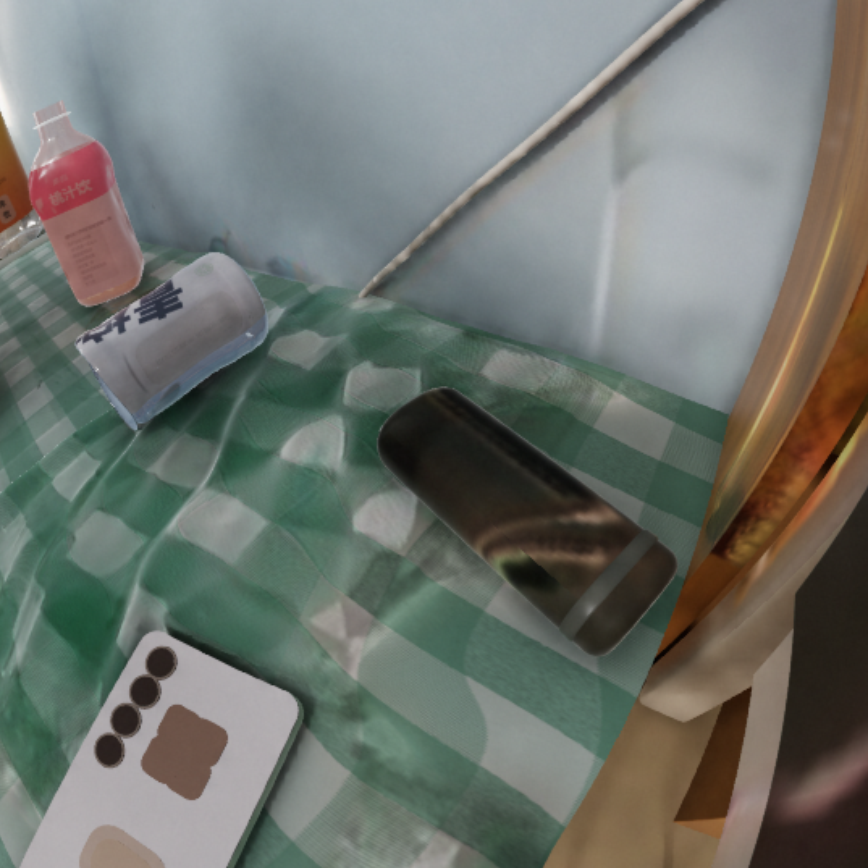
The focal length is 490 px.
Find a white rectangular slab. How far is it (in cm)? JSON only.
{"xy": [165, 762], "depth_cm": 13.8}
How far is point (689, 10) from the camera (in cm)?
12.6
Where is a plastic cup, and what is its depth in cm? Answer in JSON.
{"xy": [202, 319], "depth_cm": 27.0}
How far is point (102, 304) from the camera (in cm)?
42.8
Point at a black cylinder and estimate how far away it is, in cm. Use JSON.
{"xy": [602, 571], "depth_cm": 15.4}
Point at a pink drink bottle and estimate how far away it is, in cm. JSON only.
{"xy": [96, 277], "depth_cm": 40.1}
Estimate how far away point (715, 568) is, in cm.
16.3
